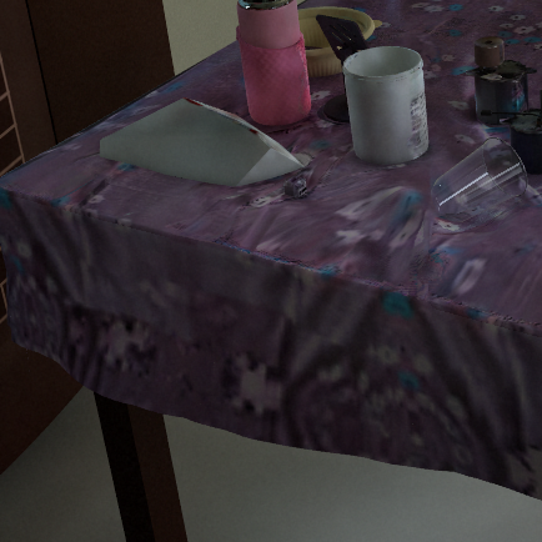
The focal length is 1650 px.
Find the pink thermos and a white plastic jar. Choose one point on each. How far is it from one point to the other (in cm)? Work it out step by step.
Pink thermos: pixel (266, 41), depth ≈ 188.1 cm
White plastic jar: pixel (377, 93), depth ≈ 177.6 cm
Offset across the image ≈ 14.6 cm
Depth offset = 188.1 − 177.6 = 10.5 cm
Total distance = √(offset across the image² + depth offset²) = √(14.6² + 10.5²) = 18.0 cm
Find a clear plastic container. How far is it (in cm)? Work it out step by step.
Location: (496, 159)
Edge pixels: (443, 216), (518, 156)
Size in the image = √((518 − 443)² + (216 − 156)²) = 96 px
Real size ≈ 9.8 cm
Distance = focal length × real size ÷ size in the image = 1650 × 9.8 ÷ 96 = 168.4 cm
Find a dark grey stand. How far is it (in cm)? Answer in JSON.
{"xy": [346, 48], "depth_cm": 191.2}
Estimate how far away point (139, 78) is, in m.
2.89
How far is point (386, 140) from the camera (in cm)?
180.5
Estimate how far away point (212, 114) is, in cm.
186.4
